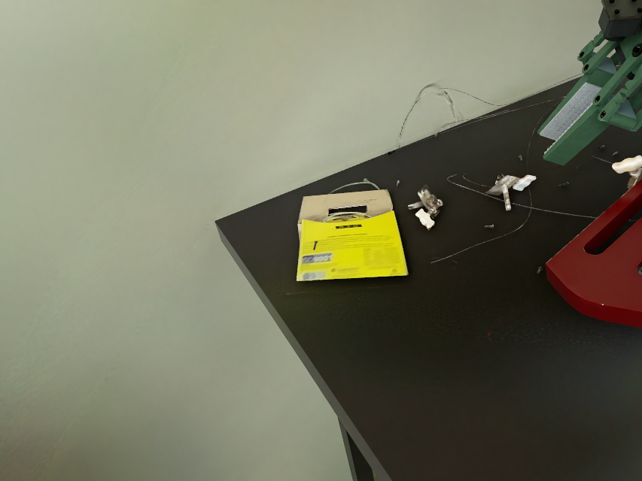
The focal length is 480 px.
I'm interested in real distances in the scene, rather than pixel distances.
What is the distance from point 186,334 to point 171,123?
0.952 ft

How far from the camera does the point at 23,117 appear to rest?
0.466m

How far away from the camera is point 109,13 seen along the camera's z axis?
461mm

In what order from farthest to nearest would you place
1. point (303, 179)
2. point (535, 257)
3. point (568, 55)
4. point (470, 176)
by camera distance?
1. point (568, 55)
2. point (303, 179)
3. point (470, 176)
4. point (535, 257)

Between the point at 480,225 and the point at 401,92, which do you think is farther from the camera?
the point at 401,92

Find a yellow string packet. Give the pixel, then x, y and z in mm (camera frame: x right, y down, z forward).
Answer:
(371, 232), at (53, -8, 506)

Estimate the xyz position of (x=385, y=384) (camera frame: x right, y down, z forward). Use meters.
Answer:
(0.048, 0.108, 0.363)

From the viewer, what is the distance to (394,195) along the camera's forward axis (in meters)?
0.584

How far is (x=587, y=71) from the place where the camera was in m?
0.440

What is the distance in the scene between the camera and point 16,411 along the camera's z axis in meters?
0.600

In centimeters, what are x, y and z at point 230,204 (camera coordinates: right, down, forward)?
(-11.4, -4.6, 60.8)

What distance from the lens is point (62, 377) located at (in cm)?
60.8

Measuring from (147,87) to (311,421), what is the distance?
0.631m

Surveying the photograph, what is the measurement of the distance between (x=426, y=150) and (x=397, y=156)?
1.58 inches

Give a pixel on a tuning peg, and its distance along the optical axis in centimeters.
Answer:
(503, 181), 52.0 centimeters

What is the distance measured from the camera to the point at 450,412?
335 mm

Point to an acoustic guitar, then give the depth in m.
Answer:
(606,279), 0.348 m

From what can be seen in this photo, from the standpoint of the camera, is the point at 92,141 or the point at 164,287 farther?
the point at 164,287

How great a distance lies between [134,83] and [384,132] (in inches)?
12.89

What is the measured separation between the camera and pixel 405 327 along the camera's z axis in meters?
0.406
